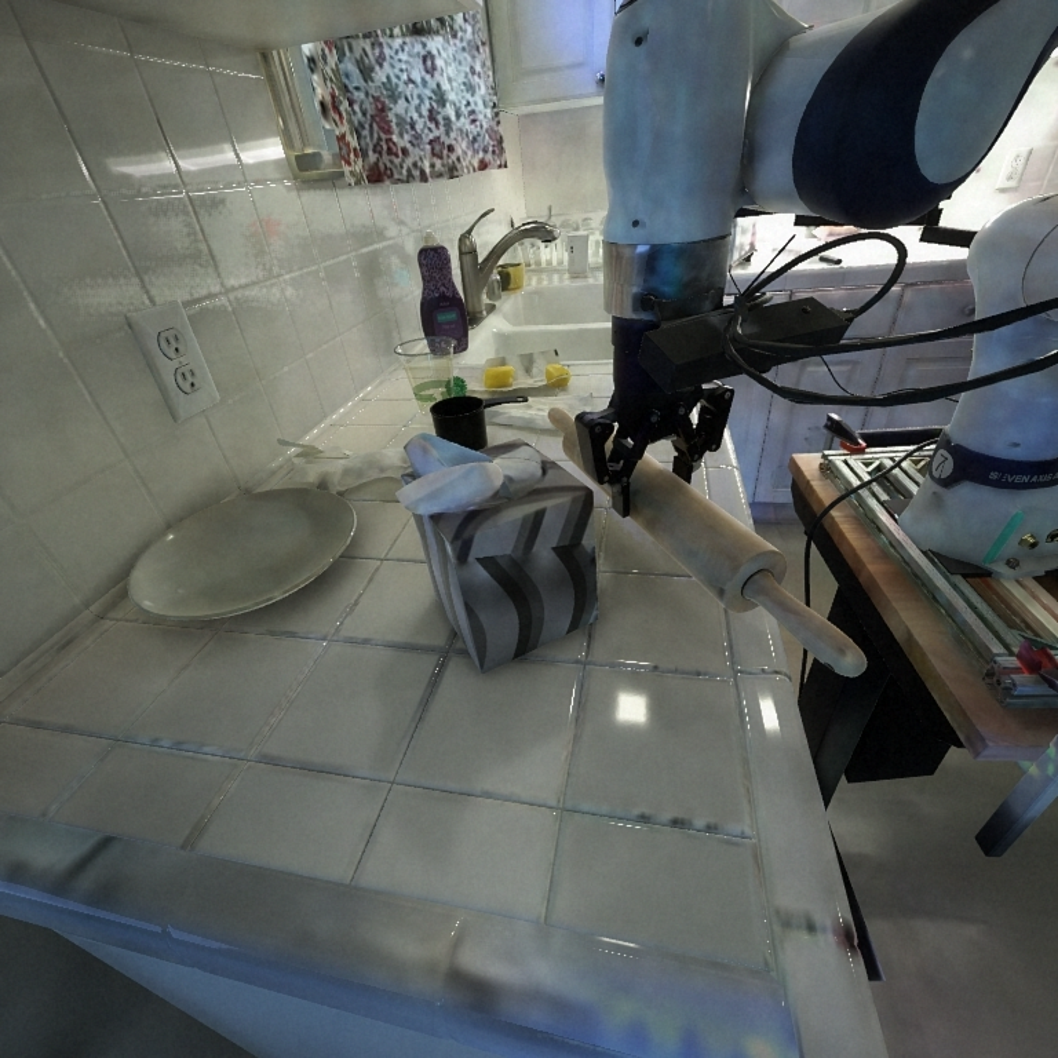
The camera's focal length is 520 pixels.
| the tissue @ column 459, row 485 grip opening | 0.071 m |
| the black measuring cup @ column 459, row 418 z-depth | 0.682 m |
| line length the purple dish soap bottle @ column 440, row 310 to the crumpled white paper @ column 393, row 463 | 0.527 m |
